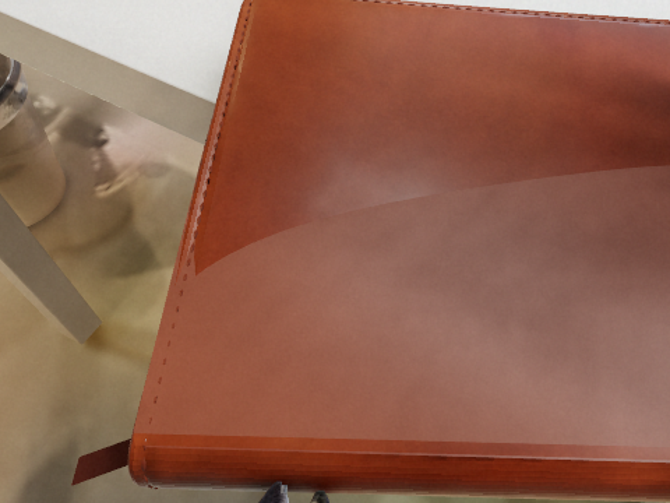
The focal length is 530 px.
The z-distance from the camera to pixel (457, 308) is 11 centimeters.
The depth offset of pixel (547, 275) relative to pixel (496, 454) is 2 centimeters.
In the real scene, pixel (496, 454) and pixel (660, 180) are separated by 9 centimeters, point to point.
distance from pixel (547, 275) to pixel (295, 363) is roughly 6 centimeters
Looking at pixel (115, 375) and pixel (660, 180), what sits nearer the lens is pixel (660, 180).
From the viewpoint of this photo, pixel (666, 159) is 14 centimeters away.
